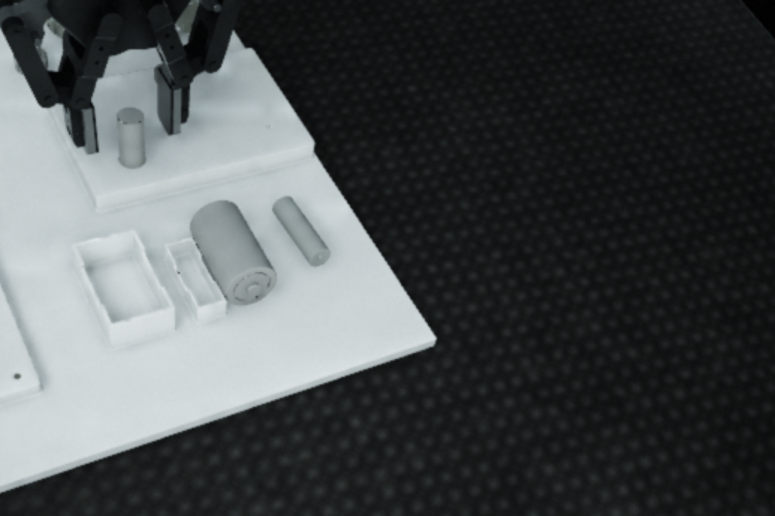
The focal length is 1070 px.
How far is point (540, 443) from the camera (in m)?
0.619
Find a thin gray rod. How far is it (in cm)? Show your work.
Location: (307, 238)
Edge pixels: (278, 200), (324, 263)
Size in pixels = √((324 - 278)² + (263 - 200)²) = 78 px
Physical size ≈ 5.1 cm
Distance from the camera = focal length × physical size / size in pixels = 1070 × 5.1 / 78 = 70.0 cm
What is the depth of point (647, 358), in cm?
66.8
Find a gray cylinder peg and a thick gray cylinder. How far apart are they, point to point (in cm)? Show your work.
Gray cylinder peg: pixel (133, 115), depth ≈ 65.3 cm
Thick gray cylinder: pixel (213, 234), depth ≈ 63.2 cm
Offset in the image plane ≈ 9.0 cm
Depth offset = 65.3 - 63.2 = 2.1 cm
Straight-line distance = √(offset in the image plane² + depth offset²) = √(9.0² + 2.1²) = 9.2 cm
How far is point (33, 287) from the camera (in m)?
0.627
